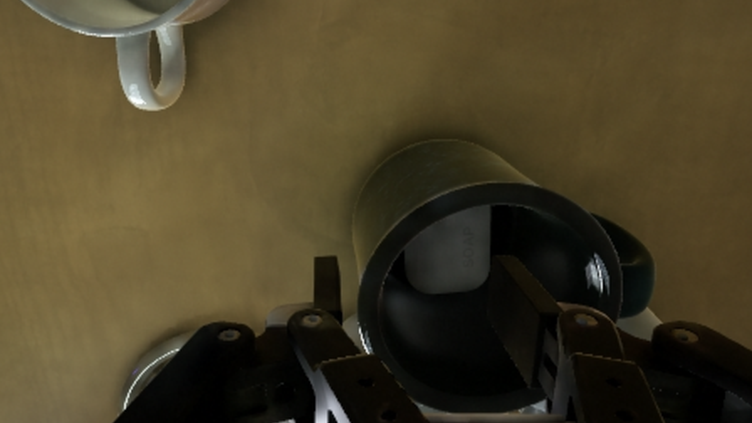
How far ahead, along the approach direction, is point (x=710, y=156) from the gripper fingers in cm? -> 12.1 centimetres
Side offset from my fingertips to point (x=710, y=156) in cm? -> right: 18.0 centimetres
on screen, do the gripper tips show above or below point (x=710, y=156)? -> below
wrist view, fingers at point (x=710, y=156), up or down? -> up
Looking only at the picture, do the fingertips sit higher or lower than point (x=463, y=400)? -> higher
